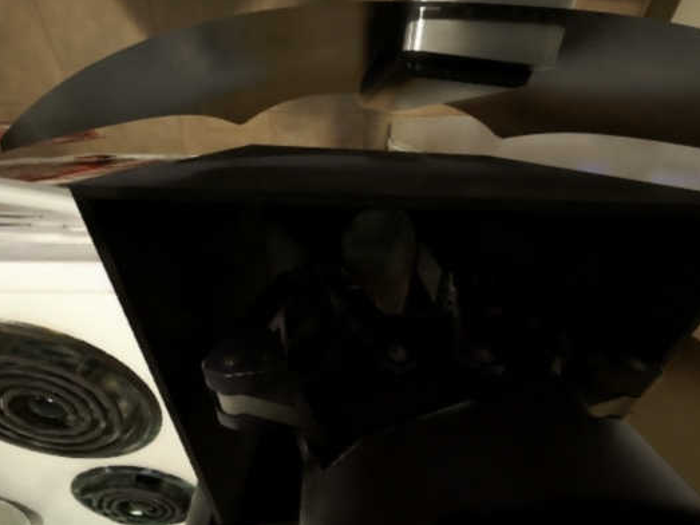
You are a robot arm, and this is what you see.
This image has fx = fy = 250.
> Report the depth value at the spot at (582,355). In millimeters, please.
84
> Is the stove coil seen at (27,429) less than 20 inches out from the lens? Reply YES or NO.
YES.
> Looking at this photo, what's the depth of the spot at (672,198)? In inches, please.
2.7
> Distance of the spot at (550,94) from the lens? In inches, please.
4.3
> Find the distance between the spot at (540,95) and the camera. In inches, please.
4.5
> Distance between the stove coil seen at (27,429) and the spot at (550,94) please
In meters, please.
0.548
